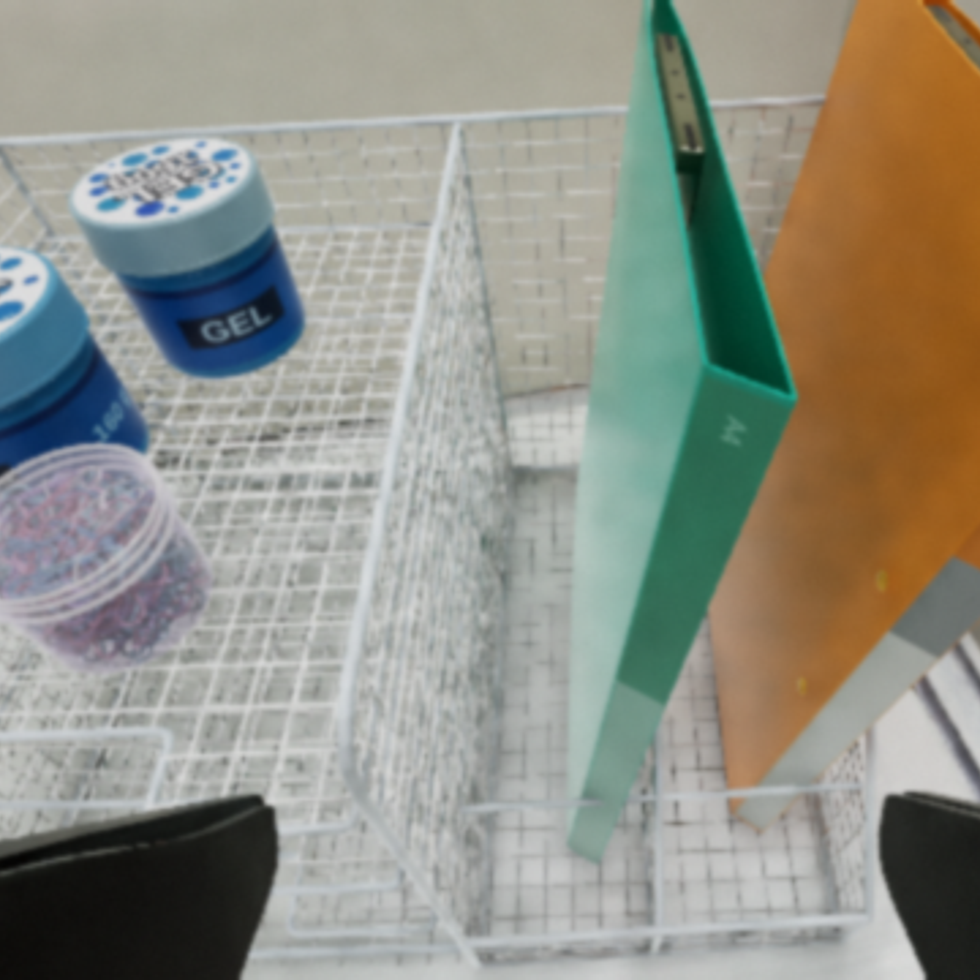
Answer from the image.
**Question:** What's the left-right, up-down, front-back correction to get the jaws on the green folder near x=679, y=240 in inches? A rough figure will do. Reply in plain English.
**Answer:** 1 in to the right, 2 in up and 4 in forward, relative to the hand.

**Question:** Before approaching the spot at x=151, y=167, how far must I move horizontally and vertically to be lined up in inches? A rough figure will do. Answer in a sentence.
**Answer:** You'd go 6 in to the left and 2 in up.

**Question:** Moving forward 2 in along where it's aimed, does the hand stay short of the white wire desk organizer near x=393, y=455? Yes or no?
**Answer:** Yes

**Question:** What is the Euclidean distance from the gripper fingertips to the small clear round container near x=132, y=624 in inches? A rough figure will do. Tell me briefly.
**Answer:** 6 in.

**Question:** Would the gripper still be short of the spot at x=956, y=303 after advancing 11 in in the direction it points? Yes or no?
**Answer:** No

